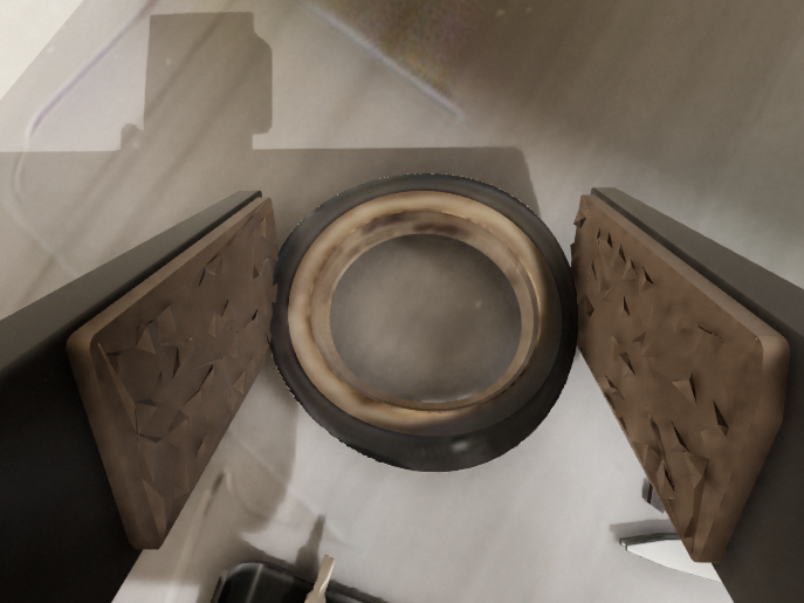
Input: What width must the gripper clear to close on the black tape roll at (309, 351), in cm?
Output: About 5.0 cm, judging by the image.
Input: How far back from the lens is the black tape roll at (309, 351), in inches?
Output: The camera is 2.9 in from the black tape roll at (309, 351).
